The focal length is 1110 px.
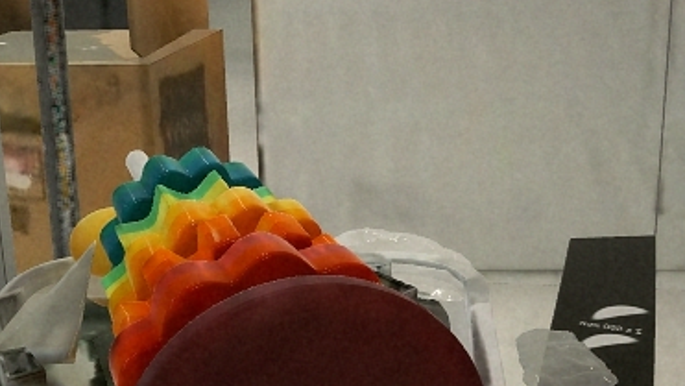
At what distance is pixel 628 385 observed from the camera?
0.581 meters

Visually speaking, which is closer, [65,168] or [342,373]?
[342,373]

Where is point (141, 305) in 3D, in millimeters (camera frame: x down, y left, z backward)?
(51, 91, -497)

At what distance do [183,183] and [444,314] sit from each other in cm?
18.6

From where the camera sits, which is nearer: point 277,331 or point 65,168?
point 277,331

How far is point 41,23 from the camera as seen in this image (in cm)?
74.0

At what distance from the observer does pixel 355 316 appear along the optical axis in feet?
1.353

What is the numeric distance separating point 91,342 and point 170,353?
258 mm

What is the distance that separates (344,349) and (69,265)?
37.2 cm

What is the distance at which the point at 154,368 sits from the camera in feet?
1.323

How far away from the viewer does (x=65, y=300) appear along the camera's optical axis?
1.972 ft

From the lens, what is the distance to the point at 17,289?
2.260 feet

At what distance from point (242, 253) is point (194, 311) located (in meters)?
0.032

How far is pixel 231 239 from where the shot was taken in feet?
1.560

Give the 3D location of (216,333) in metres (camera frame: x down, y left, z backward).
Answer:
(0.051, 0.046, -0.401)

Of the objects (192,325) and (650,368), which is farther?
(650,368)

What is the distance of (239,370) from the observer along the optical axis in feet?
1.307
